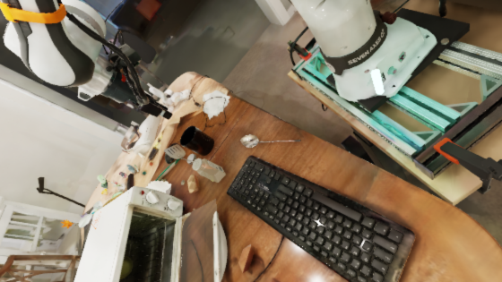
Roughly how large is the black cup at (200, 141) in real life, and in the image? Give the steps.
True span ≈ 12.6 cm
Endpoints: (183, 133), (213, 148)
Apparent span = sqrt((213 - 183)^2 + (148 - 133)^2) = 34 px
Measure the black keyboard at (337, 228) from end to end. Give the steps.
True span ≈ 44.1 cm
Endpoints: (242, 165), (402, 271)
Apparent span = sqrt((402 - 242)^2 + (271 - 165)^2) = 192 px
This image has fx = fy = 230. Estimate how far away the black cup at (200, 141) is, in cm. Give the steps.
Depth = focal length * true span / apparent span = 230 * 12.6 / 34 = 85.2 cm
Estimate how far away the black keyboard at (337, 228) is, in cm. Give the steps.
Depth = focal length * true span / apparent span = 230 * 44.1 / 192 = 52.8 cm
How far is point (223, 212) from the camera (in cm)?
70.0
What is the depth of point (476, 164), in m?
0.362
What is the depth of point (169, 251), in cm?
72.8
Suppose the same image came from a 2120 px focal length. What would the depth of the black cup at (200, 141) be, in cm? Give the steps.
Depth = focal length * true span / apparent span = 2120 * 12.6 / 34 = 785.6 cm
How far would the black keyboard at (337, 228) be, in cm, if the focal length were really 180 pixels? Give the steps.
Depth = focal length * true span / apparent span = 180 * 44.1 / 192 = 41.3 cm
